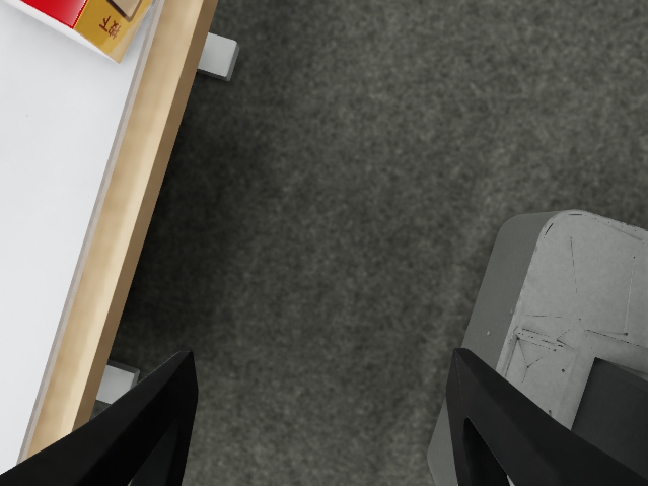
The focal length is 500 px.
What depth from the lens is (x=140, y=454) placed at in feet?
0.269

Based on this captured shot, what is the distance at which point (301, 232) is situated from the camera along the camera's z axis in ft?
3.127

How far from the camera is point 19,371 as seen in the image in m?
0.310

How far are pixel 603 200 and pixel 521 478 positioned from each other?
999mm

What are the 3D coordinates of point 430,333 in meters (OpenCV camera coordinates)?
(0.203, 0.172, 0.949)

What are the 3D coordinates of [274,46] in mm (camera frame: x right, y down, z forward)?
(-95, -375, 947)

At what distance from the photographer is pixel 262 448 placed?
965 millimetres

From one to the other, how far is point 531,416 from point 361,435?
946 mm

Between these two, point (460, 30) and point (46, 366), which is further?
point (460, 30)

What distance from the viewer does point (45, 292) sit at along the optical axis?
30.8 centimetres

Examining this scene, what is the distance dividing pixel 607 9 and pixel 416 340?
28.08 inches

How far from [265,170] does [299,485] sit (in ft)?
2.007

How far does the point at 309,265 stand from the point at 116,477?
88.0cm

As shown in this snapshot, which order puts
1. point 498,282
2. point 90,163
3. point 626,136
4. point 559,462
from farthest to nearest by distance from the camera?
point 626,136
point 498,282
point 90,163
point 559,462

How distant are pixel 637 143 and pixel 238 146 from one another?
2.457ft

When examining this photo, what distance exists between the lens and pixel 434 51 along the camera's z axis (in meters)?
0.937

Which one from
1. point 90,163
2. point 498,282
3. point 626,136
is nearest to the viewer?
point 90,163

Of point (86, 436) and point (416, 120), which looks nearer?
point (86, 436)

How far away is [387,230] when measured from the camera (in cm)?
94.7

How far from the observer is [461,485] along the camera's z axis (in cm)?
10.0

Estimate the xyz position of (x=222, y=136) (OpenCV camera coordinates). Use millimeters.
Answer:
(-195, -204, 954)

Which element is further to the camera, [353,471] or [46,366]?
[353,471]

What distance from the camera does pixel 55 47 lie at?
0.999ft
